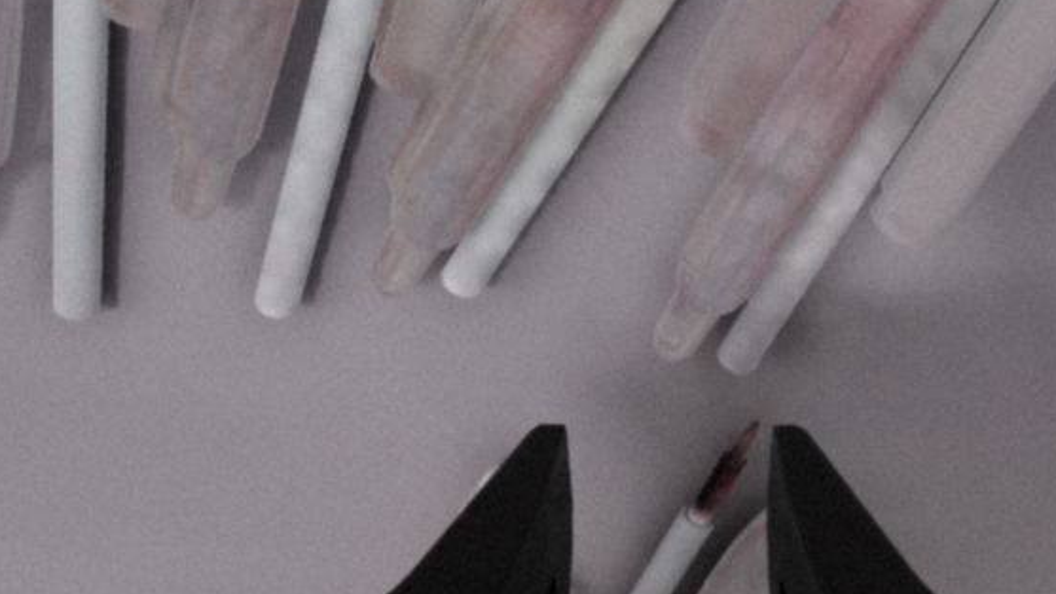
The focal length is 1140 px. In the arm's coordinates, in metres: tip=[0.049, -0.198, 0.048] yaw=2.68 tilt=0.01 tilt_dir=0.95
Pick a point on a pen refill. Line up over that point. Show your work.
Pen refill: at (71, 52)
Spot straight below the gripper: (674, 210)
Offset right in the picture ≈ -0.072 m
Offset up in the picture ≈ 0.027 m
Picture right, in the arm's axes = (cos(yaw), sin(yaw)) = (cos(2.68), sin(2.68)) = (-0.895, 0.445)
Picture up, in the arm's axes = (-sin(yaw), cos(yaw)) = (-0.445, -0.895)
Move = offset right × picture right + offset up × picture up = -0.072 × (-0.895, 0.445) + 0.027 × (-0.445, -0.895) = (0.052, -0.056) m
New position = tip + move = (0.049, -0.198) + (0.052, -0.056) = (0.101, -0.254) m
Length of the move = √(0.052² + (-0.056)²) = 0.076 m
Lined up to begin with (within 0.02 m)? 0.076 ≥ 0.02, so no
